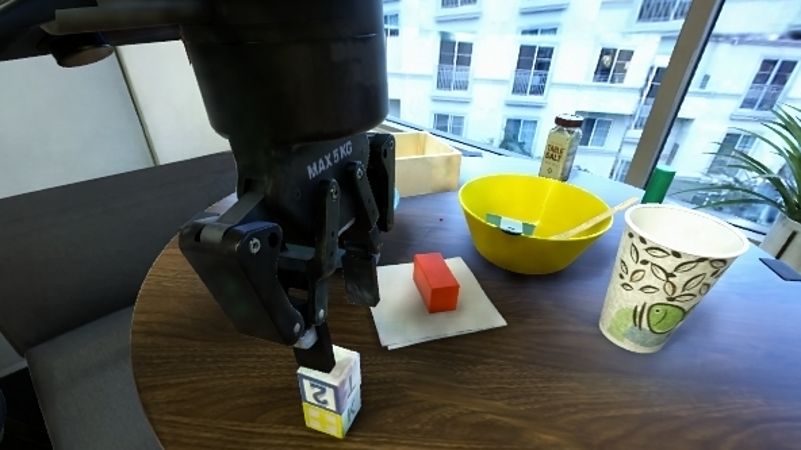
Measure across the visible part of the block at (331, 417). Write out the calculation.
Real span ≈ 3.7 cm
Opposite edges: (305, 424), (358, 410)
Span in pixels = √((358 − 305)² + (424 − 410)²) = 55 px
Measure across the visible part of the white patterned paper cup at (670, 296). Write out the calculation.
Real span ≈ 12.7 cm
Opposite edges: (658, 349), (692, 209)
Span in pixels = √((692 − 658)² + (349 − 209)²) = 144 px
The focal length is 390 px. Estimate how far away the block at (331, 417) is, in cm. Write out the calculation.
Depth = focal length × real span / span in pixels = 390 × 3.7 / 55 = 26.2 cm
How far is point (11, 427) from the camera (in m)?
1.047
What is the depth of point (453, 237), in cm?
51.4
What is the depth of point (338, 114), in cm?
13.9
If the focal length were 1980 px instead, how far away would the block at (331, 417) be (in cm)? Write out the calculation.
Depth = focal length × real span / span in pixels = 1980 × 3.7 / 55 = 133.2 cm
